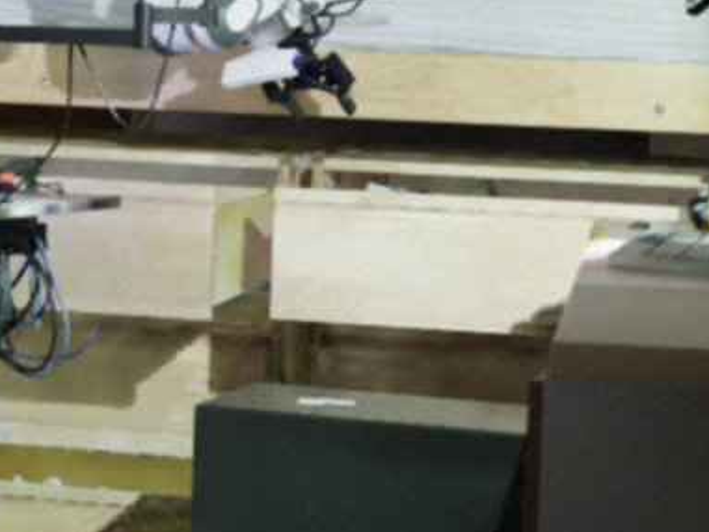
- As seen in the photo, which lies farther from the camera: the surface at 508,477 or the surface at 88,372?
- The surface at 88,372.
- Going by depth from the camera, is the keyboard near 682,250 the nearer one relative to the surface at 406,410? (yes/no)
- Yes.
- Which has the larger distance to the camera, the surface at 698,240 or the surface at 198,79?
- The surface at 198,79.
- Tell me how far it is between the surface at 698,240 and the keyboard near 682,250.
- Roughly 17 centimetres.
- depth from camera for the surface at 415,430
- Roughly 330 centimetres.
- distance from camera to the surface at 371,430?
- Roughly 332 centimetres.
